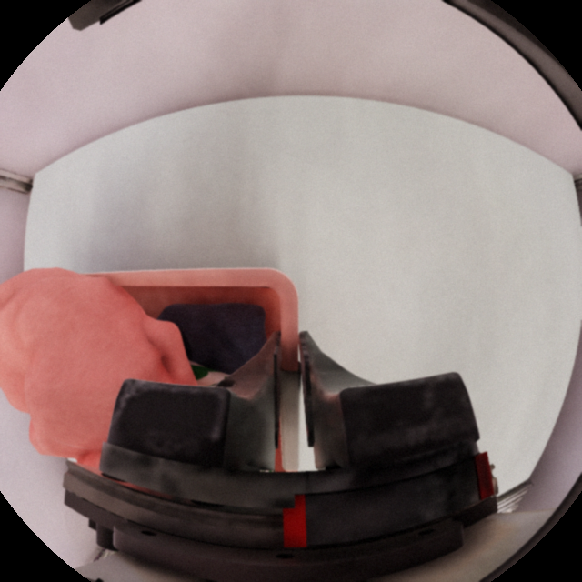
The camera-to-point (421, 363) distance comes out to 9.7 in.
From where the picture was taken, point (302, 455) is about 10.2 in away.
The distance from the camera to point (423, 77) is 6.7 in.
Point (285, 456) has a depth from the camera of 5.5 in.
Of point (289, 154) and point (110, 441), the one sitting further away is point (289, 154).
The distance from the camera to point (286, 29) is 5.1 in.
